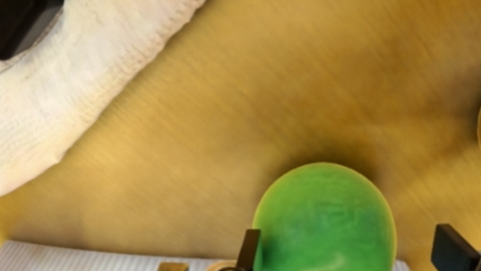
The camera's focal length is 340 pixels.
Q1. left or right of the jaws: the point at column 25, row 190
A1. left

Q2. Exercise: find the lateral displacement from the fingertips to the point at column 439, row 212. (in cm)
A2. 7.4 centimeters to the right

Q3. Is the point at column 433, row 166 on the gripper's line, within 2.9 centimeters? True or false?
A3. false

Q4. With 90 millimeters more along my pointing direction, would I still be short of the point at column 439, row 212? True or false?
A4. false

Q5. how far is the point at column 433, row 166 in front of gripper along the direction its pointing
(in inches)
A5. around 1.3 inches

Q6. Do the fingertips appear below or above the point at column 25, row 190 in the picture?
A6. below

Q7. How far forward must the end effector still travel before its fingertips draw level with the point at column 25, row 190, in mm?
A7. around 35 millimeters

